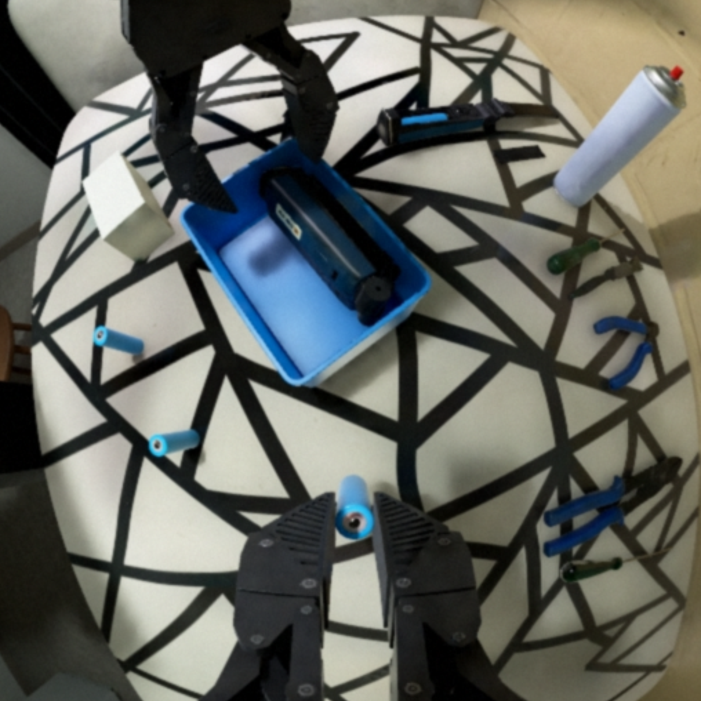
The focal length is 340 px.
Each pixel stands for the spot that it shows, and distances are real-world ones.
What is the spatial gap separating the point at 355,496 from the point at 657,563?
1.646 feet

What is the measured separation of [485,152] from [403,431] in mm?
348

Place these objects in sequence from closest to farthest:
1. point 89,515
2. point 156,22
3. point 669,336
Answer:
point 156,22, point 89,515, point 669,336

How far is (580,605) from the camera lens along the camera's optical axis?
0.275 m

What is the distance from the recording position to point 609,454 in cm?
30.4

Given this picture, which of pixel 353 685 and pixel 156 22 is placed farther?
pixel 353 685

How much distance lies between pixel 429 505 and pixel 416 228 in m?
0.281

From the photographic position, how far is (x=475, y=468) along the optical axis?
12.04 inches

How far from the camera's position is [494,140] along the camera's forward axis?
362 mm

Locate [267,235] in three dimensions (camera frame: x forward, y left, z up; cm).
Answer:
(33.8, 8.7, 12.1)

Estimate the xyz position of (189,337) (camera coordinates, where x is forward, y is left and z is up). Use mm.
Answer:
(327, 165, 13)

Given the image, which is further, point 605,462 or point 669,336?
point 669,336

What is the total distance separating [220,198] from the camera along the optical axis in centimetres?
21.4

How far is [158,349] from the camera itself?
12.80 inches

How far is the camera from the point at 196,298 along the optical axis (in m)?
0.333

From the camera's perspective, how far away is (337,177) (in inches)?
10.12

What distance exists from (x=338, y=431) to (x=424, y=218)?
236 mm
